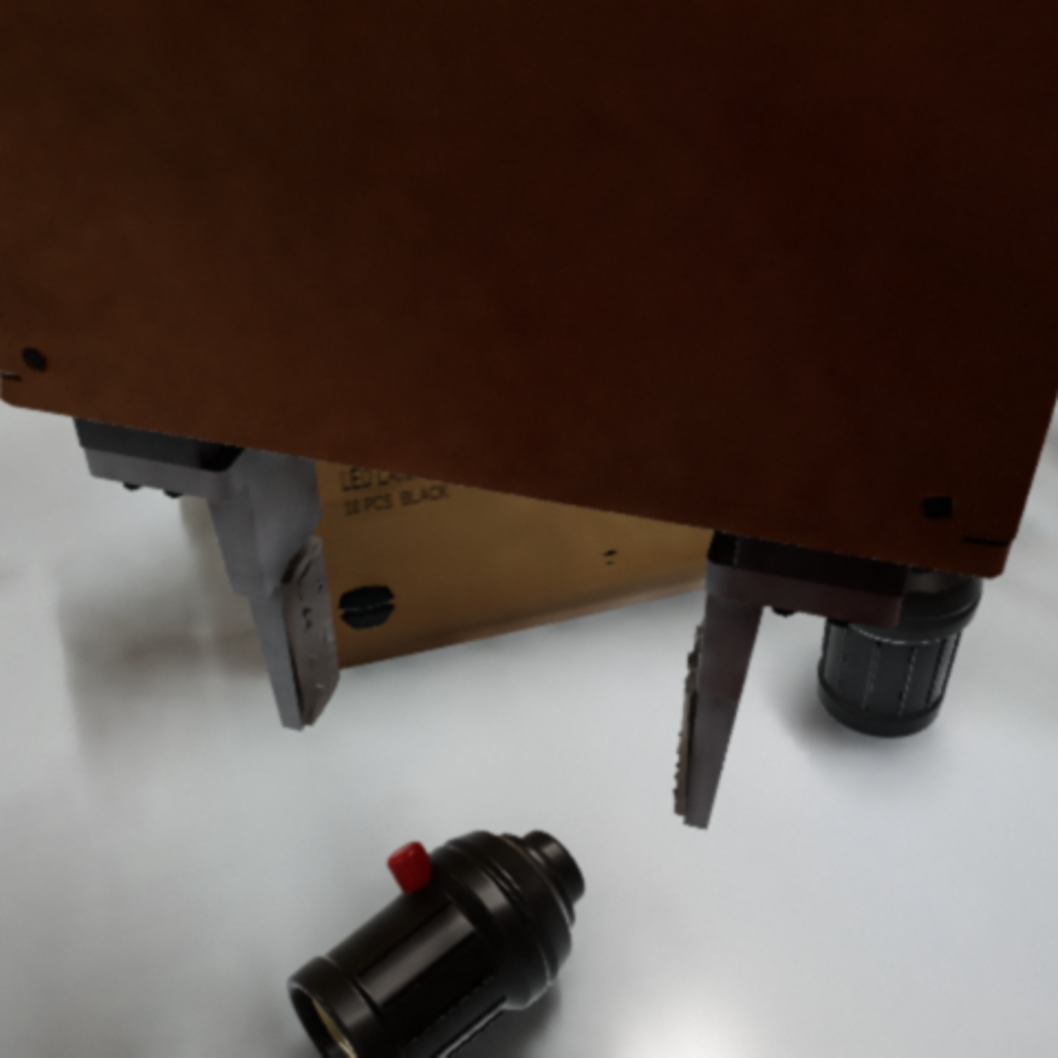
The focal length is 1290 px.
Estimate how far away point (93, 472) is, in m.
0.219
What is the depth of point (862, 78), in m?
0.136
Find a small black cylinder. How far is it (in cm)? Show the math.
Pixel: (474, 948)
Edge pixels: (306, 1031), (570, 855)
Apparent size = sqrt((570 - 306)**2 + (1031 - 855)**2) = 317 px
Actual size ~ 7.1 cm
Depth = focal length * actual size / apparent size = 1290 * 7.1 / 317 = 28.9 cm
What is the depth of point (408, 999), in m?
0.267
